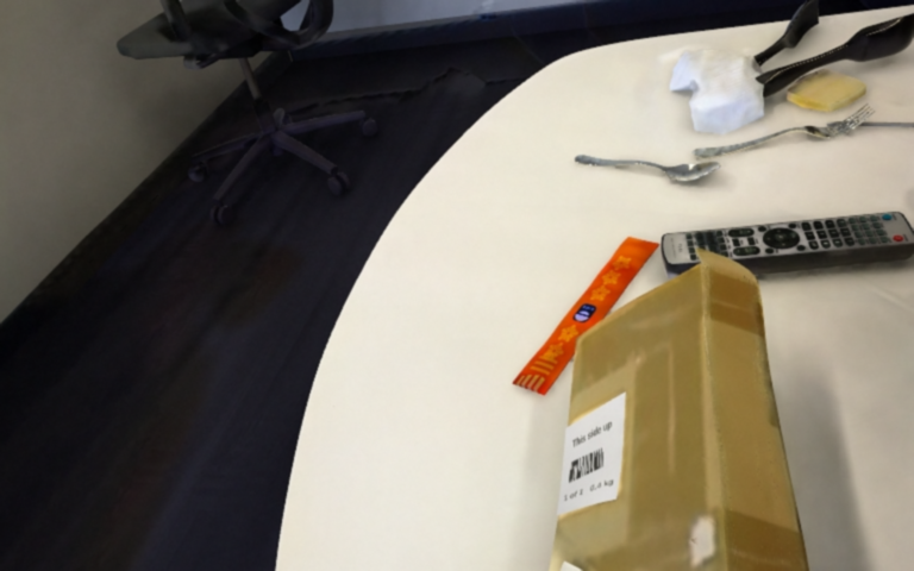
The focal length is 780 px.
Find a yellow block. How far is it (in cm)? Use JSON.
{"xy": [840, 89], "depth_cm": 88.1}
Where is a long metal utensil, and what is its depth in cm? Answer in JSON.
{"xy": [706, 151], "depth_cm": 85.1}
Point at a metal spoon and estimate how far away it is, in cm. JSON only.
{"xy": [677, 175], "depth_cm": 82.6}
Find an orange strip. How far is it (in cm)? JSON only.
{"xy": [575, 322], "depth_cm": 67.4}
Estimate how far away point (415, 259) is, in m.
0.808
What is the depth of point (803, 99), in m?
0.881
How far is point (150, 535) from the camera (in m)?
1.574
